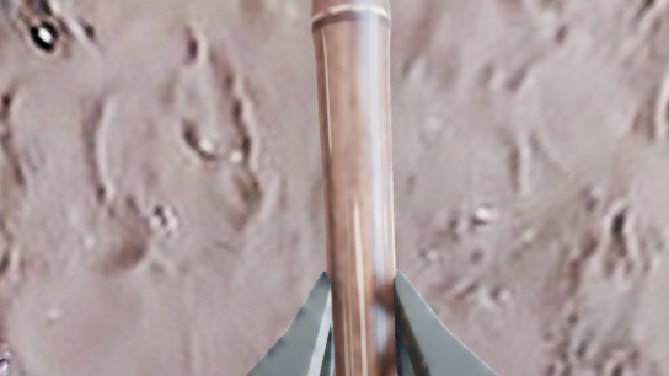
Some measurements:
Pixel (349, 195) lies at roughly 9.1 cm from the camera.
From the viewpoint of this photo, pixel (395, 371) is 10.1 cm away.
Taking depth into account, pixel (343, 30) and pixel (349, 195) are 4.3 cm apart.
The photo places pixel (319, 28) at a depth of 8.9 cm.
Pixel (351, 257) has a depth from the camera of 9.3 cm.
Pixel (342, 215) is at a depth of 9.2 cm.
